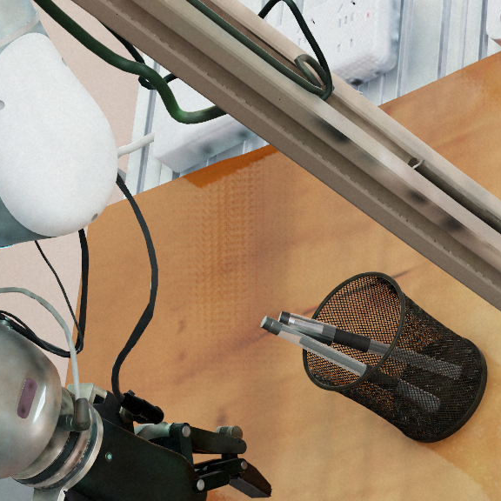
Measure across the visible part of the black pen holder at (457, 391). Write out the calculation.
Real size ≈ 8.0 cm
Edge pixels: (360, 404), (431, 316)
Size in the image = √((431 - 360)² + (404 - 316)²) = 113 px
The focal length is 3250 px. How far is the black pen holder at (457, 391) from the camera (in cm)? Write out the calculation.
Distance = focal length × real size / size in the image = 3250 × 8.0 / 113 = 230.1 cm
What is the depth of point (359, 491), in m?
2.343
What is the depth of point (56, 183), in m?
2.005
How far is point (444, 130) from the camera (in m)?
2.463
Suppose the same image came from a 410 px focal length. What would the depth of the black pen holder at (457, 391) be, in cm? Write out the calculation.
Distance = focal length × real size / size in the image = 410 × 8.0 / 113 = 29.0 cm
